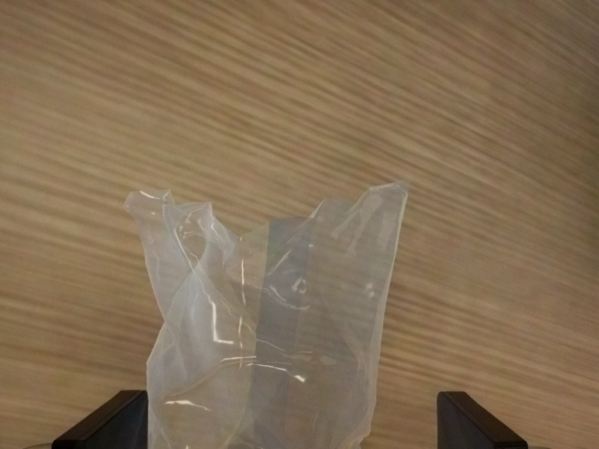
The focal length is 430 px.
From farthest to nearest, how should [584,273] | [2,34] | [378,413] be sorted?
[584,273] → [378,413] → [2,34]

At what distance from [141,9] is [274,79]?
0.051 meters

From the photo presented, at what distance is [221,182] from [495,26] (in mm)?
137

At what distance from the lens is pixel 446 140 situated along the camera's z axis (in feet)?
0.620

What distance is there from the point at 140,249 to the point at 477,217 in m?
0.147

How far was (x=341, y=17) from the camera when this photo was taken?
0.553ft

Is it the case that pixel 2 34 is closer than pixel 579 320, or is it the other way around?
pixel 2 34

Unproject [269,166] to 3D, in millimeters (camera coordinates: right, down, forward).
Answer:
(-12, -23, 169)

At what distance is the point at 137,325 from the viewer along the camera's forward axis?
163 millimetres

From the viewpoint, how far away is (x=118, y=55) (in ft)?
0.487

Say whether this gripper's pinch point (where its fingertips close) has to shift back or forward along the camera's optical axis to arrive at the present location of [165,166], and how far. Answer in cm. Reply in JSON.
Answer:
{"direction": "forward", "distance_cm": 1.9}

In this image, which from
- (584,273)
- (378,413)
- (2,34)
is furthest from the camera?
(584,273)

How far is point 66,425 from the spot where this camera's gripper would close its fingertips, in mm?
89

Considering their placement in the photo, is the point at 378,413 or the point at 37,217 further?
the point at 378,413

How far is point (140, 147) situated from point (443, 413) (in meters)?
0.131

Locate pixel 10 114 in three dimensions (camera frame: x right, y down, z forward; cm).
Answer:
(-9.5, -3.6, 14.2)

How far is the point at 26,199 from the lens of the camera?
0.481 feet

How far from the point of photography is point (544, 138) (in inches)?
8.02

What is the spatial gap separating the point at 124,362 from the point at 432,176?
0.148 metres

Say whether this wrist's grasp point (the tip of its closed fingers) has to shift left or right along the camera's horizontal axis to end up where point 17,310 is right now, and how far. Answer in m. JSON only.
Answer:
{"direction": "left", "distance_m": 0.097}

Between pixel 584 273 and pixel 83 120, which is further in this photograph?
pixel 584 273

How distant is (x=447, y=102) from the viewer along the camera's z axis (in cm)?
18.7

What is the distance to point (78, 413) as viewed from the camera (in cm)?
16.1

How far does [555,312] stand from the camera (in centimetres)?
22.0

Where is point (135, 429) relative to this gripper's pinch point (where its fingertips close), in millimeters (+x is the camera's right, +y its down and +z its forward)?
(-42, -3, -24)

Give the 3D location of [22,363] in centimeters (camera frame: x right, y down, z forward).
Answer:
(-9.9, 4.9, 15.3)

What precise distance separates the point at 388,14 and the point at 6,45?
0.452ft
